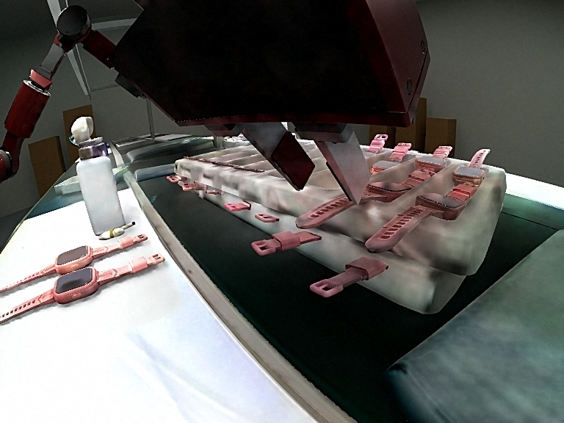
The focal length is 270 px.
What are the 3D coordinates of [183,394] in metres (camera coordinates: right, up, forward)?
(-0.058, -0.108, 0.129)

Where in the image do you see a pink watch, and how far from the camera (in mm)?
(435, 203), 214 mm

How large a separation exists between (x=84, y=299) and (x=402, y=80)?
29.5cm

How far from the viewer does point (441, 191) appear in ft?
0.96

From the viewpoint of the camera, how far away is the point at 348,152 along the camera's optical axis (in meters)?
0.15

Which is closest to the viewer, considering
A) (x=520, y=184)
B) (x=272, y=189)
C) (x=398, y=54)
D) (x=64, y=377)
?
(x=398, y=54)

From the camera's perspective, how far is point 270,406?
12.3 cm

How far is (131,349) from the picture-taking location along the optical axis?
0.16 metres

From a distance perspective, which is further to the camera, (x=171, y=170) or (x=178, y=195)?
(x=171, y=170)

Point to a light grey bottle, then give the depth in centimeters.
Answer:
[99, 170], 32.3 centimeters

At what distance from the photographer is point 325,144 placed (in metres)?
0.13

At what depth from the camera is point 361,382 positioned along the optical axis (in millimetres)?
125

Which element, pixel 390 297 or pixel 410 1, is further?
pixel 390 297

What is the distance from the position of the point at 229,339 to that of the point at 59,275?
9.47 inches

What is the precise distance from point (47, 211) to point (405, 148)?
794 millimetres

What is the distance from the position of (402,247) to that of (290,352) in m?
0.11

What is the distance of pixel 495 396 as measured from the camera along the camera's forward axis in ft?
0.26

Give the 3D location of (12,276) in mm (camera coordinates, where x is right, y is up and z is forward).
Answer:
(-368, -89, 234)

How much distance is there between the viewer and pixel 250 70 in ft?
0.29
